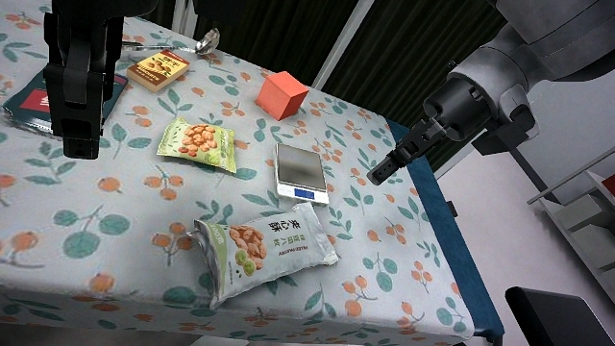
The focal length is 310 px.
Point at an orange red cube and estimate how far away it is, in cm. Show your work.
Location: (275, 91)
Opposite edges: (267, 112), (294, 77)
Span in pixels = sqrt((294 - 267)^2 + (112 - 77)^2) = 44 px
True span ≈ 9.8 cm
Depth = focal length * true span / span in pixels = 310 * 9.8 / 44 = 69.0 cm
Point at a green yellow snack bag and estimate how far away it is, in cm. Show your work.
Location: (220, 150)
Opposite edges: (164, 134), (233, 150)
Span in pixels = sqrt((233 - 164)^2 + (150 - 134)^2) = 71 px
True span ≈ 10.9 cm
Depth = focal length * true span / span in pixels = 310 * 10.9 / 71 = 47.6 cm
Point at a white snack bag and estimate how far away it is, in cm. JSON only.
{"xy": [284, 236], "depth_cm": 44.2}
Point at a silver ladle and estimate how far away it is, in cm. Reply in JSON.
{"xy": [204, 48], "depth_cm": 66.6}
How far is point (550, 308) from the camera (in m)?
1.090
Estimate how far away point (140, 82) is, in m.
0.546
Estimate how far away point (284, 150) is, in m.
0.594
